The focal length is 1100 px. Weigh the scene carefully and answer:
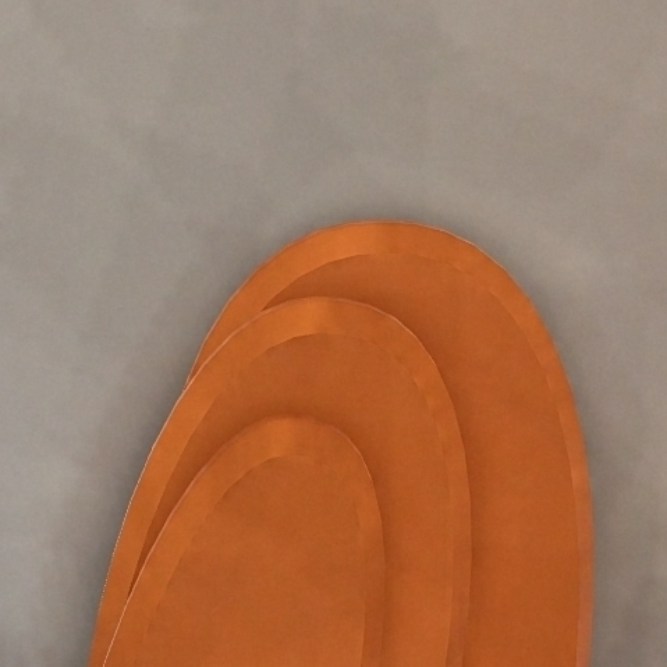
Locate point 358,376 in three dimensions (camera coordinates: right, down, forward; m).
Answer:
(0.002, 0.003, 0.074)

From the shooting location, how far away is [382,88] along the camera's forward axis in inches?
2.92

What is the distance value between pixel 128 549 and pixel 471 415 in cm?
2.6

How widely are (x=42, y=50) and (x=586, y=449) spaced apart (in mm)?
48

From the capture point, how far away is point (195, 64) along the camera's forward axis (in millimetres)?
72

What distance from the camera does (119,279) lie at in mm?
76

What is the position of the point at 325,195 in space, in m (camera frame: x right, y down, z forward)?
(-0.001, -0.010, 0.076)

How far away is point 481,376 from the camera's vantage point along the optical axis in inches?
3.08

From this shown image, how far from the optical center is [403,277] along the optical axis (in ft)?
0.247

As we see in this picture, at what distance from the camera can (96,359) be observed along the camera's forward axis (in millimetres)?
78

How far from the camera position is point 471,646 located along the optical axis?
85mm

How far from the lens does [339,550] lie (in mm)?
74

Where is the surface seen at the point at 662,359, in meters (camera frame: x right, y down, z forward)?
(0.023, 0.002, 0.082)

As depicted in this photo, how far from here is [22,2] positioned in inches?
2.75
